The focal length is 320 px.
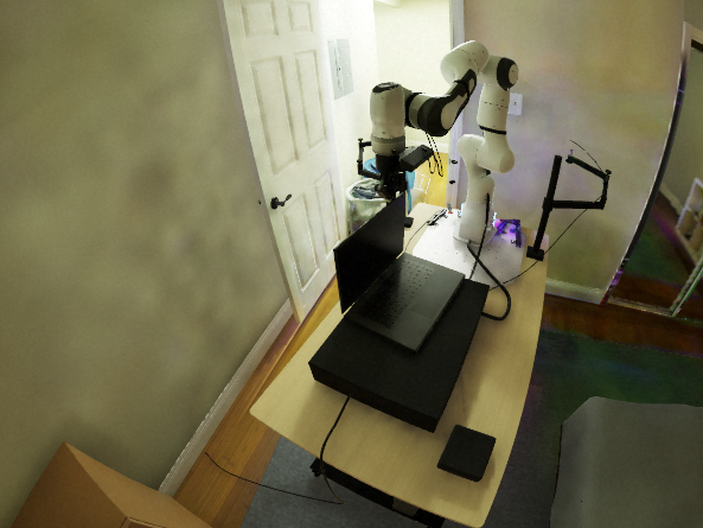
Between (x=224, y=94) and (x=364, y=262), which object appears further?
(x=224, y=94)

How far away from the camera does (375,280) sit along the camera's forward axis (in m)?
1.00

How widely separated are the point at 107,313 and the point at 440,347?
1.11 metres

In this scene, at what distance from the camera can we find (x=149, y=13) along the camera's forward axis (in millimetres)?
741

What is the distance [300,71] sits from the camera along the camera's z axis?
58.96 inches

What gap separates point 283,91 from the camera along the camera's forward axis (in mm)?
1435

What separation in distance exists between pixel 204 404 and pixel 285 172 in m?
1.30

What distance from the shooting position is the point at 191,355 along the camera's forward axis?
1.35 metres

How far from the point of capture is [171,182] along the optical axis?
1.10 m

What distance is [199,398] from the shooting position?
1424 millimetres

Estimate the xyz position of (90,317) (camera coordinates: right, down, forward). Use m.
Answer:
(-0.903, 0.180, 0.838)

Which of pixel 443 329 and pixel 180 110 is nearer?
pixel 443 329

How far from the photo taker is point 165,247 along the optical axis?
3.714 feet

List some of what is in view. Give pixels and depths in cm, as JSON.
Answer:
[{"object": "door", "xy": [287, 16], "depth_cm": 125.5}, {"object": "laptop", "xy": [410, 301], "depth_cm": 89.6}]

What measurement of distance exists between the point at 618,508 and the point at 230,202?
2.07 m

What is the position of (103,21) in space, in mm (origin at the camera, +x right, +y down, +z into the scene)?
(-803, -792, 599)

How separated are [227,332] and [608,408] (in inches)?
72.10

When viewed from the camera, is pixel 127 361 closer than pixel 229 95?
Yes
